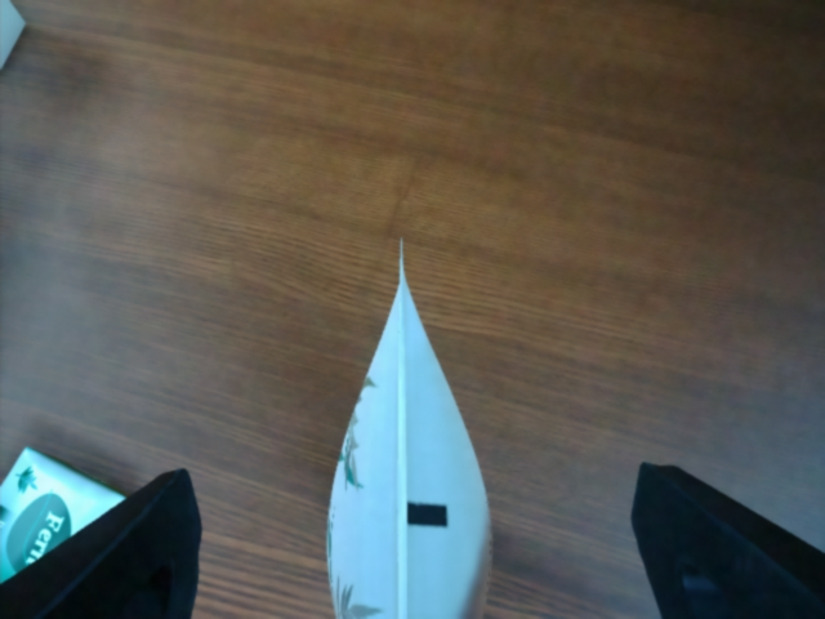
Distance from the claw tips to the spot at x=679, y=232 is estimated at 28 cm.
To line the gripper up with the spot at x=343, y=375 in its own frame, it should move 3 cm to the left and 9 cm down.
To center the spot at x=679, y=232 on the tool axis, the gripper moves 15 cm to the right and 4 cm down.
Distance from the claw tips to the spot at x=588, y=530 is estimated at 20 cm.
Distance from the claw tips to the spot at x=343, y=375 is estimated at 20 cm.
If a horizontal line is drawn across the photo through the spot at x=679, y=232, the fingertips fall below it.
